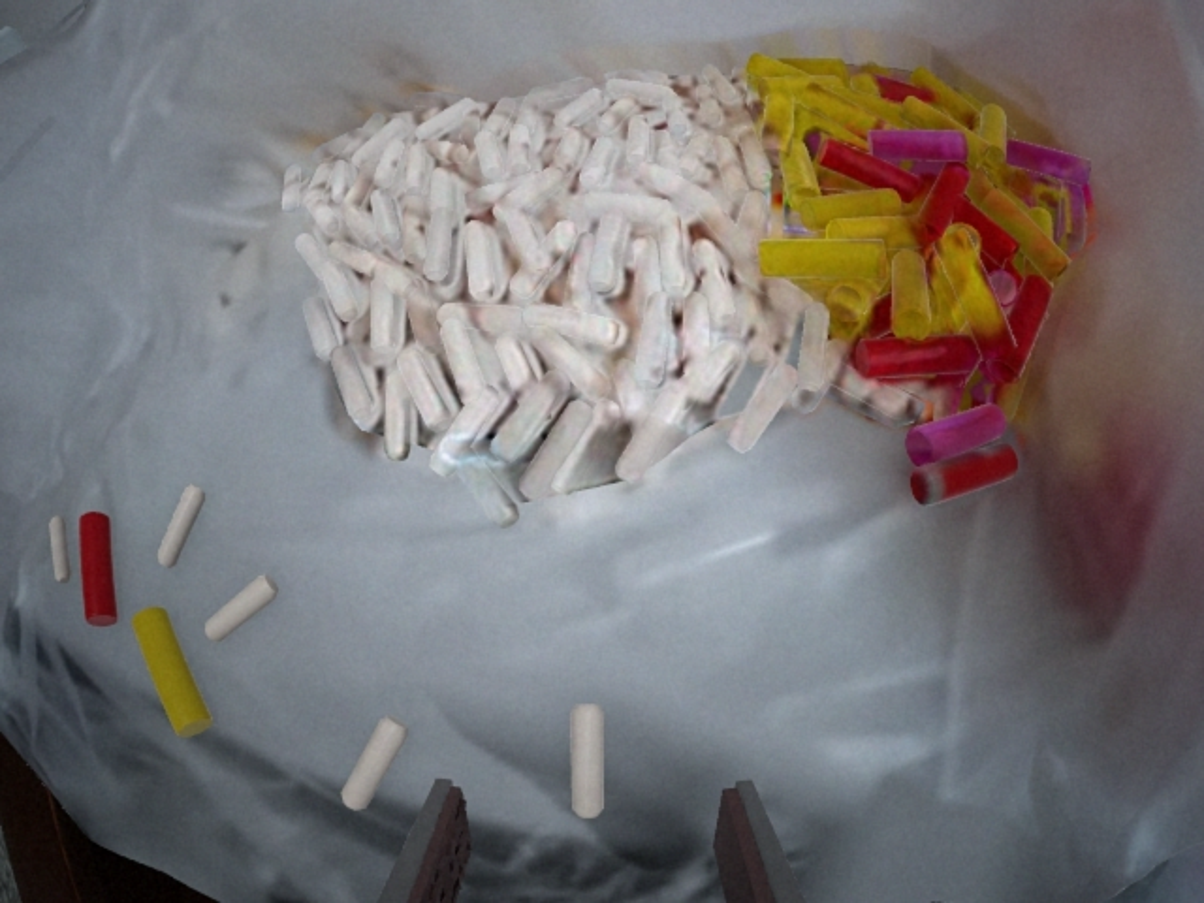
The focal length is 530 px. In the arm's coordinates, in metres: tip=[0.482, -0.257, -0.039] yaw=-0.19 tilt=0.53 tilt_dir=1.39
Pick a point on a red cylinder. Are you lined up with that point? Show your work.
Red cylinder: pixel (871, 362)
Spot straight below the gripper: (595, 793)
Offset right in the picture ≈ 0.090 m
Offset up in the picture ≈ 0.125 m
Picture right, in the arm's axes = (cos(yaw), sin(yaw)) = (cos(-0.19), sin(-0.19)) = (0.982, -0.189)
Picture up, in the arm's axes = (-sin(yaw), cos(yaw)) = (0.189, 0.982)
Move = offset right × picture right + offset up × picture up = 0.090 × (0.982, -0.189) + 0.125 × (0.189, 0.982) = (0.112, 0.106) m
Goal = tip + move = (0.482, -0.257) + (0.112, 0.106) = (0.594, -0.151) m
Distance to move = √(0.112² + 0.106²) = 0.154 m
Lined up (within 0.02 m)? 0.154 ≥ 0.02, so no
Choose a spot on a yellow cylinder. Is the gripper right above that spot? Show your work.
Yellow cylinder: pixel (868, 266)
Spot straight below the gripper: (595, 793)
Offset right in the picture ≈ 0.090 m
Offset up in the picture ≈ 0.153 m
Picture right, in the arm's axes = (cos(yaw), sin(yaw)) = (cos(-0.19), sin(-0.19)) = (0.982, -0.189)
Picture up, in the arm's axes = (-sin(yaw), cos(yaw)) = (0.189, 0.982)
Move = offset right × picture right + offset up × picture up = 0.090 × (0.982, -0.189) + 0.153 × (0.189, 0.982) = (0.117, 0.133) m
Goal = tip + move = (0.482, -0.257) + (0.117, 0.133) = (0.599, -0.124) m
Distance to move = √(0.117² + 0.133²) = 0.177 m
Lined up (within 0.02 m)? 0.177 ≥ 0.02, so no
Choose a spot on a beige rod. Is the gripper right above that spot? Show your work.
Beige rod: pixel (522, 429)
Spot straight below the gripper: (595, 793)
Offset right in the picture ≈ -0.023 m
Offset up in the picture ≈ 0.103 m
Picture right, in the arm's axes = (cos(yaw), sin(yaw)) = (cos(-0.19), sin(-0.19)) = (0.982, -0.189)
Picture up, in the arm's axes = (-sin(yaw), cos(yaw)) = (0.189, 0.982)
Move = offset right × picture right + offset up × picture up = -0.023 × (0.982, -0.189) + 0.103 × (0.189, 0.982) = (-0.003, 0.105) m
Goal = tip + move = (0.482, -0.257) + (-0.003, 0.105) = (0.479, -0.152) m
Distance to move = √((-0.003)² + 0.105²) = 0.105 m
Lined up (within 0.02 m)? 0.105 ≥ 0.02, so no
